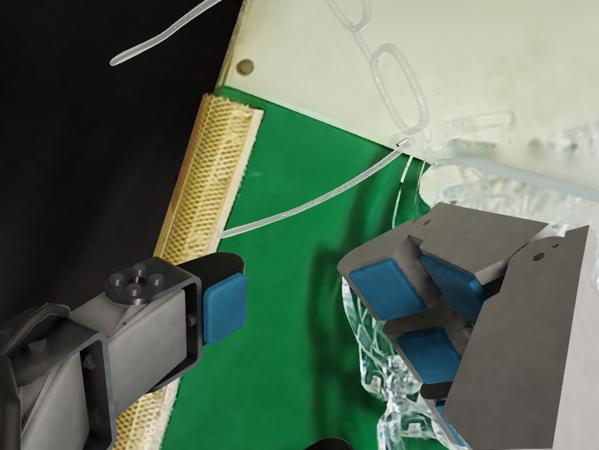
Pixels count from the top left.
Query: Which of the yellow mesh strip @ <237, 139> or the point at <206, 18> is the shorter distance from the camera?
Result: the yellow mesh strip @ <237, 139>
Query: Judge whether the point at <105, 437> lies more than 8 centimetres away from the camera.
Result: yes
